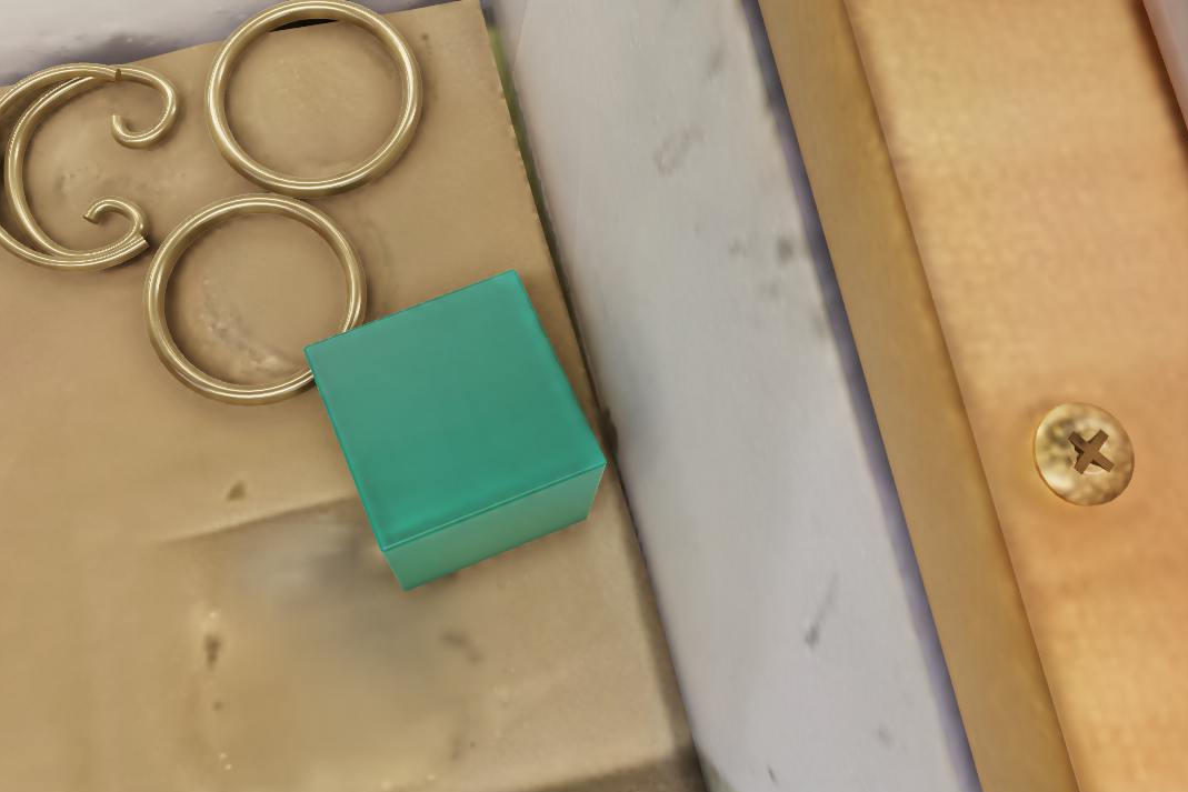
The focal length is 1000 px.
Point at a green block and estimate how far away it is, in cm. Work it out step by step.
Pixel: (447, 450)
Endpoints: (350, 471), (569, 383)
Size in pixels = sqrt((569 - 350)^2 + (471 - 383)^2) = 236 px
Physical size ≈ 2.9 cm
Distance = focal length * physical size / size in pixels = 1000 * 2.9 / 236 = 12.3 cm
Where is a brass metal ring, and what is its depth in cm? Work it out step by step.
Pixel: (215, 108)
Endpoints: (204, 99), (422, 99)
Size in pixels = 422 - 204 = 218 px
Physical size ≈ 3.6 cm
Distance = focal length * physical size / size in pixels = 1000 * 3.6 / 218 = 16.5 cm
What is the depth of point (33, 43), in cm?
16.6
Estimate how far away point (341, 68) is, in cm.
16.9
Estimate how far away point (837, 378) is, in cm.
8.0
